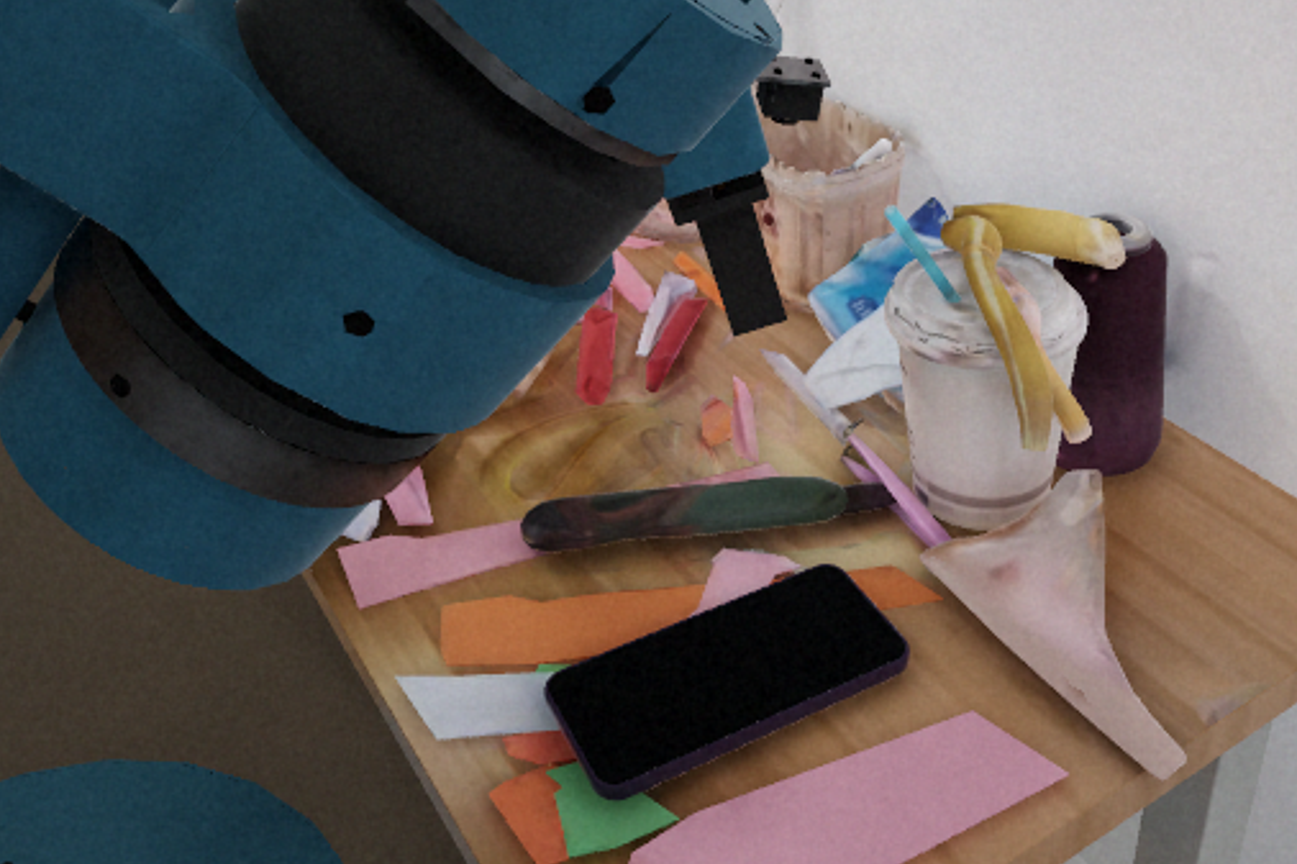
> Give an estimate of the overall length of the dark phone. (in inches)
About 5.8 inches, I think.
